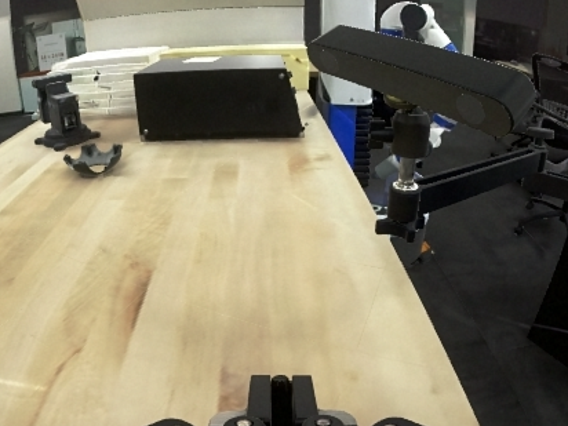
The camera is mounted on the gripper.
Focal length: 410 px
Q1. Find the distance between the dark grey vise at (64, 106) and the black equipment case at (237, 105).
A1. It's about 378 mm.

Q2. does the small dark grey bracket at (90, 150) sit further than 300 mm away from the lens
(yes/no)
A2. yes

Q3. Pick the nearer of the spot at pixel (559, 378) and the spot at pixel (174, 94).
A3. the spot at pixel (174, 94)

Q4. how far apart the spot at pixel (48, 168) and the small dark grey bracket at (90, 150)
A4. The distance is about 93 mm.

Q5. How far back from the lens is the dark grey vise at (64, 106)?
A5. 777 mm.

